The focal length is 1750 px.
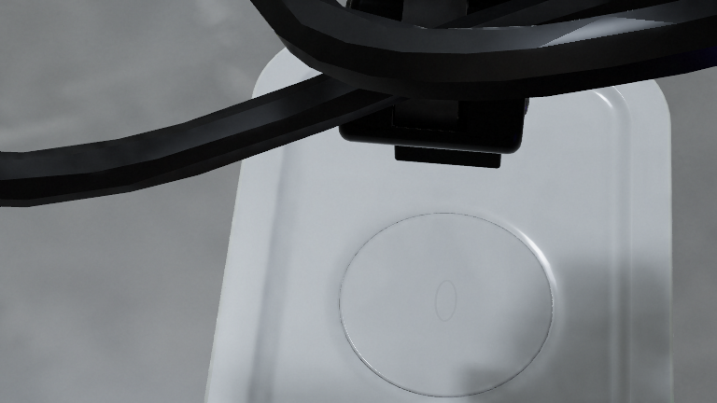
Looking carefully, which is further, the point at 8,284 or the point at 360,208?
the point at 8,284

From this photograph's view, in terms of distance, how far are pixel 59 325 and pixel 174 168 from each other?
42.5 centimetres

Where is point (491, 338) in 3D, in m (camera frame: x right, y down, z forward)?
(0.031, 0.032, 0.404)

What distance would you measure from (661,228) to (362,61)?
284 millimetres

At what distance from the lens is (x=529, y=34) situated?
0.14m

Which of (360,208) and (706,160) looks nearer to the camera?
(360,208)

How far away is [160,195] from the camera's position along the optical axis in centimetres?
62.1

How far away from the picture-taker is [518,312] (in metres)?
0.41

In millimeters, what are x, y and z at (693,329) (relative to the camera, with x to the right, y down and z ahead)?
(112, 43, 587)

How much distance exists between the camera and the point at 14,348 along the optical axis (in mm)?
588

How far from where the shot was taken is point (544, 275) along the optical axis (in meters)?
0.41

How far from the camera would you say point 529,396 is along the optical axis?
1.297ft

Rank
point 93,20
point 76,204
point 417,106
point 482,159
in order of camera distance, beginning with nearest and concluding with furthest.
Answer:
1. point 417,106
2. point 482,159
3. point 76,204
4. point 93,20

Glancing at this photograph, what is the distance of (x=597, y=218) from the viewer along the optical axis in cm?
42.2

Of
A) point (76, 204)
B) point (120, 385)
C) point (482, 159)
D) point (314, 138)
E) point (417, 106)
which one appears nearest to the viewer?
point (417, 106)

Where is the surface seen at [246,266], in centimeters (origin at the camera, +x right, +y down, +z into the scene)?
(-2.6, 1.5, 41.4)

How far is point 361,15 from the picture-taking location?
0.484 feet

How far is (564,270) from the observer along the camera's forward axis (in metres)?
0.41

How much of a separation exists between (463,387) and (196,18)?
30.4cm

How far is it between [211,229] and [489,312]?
0.727 feet

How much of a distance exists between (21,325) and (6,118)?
8.8 cm

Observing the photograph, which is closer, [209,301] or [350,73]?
[350,73]

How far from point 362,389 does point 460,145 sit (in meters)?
0.15
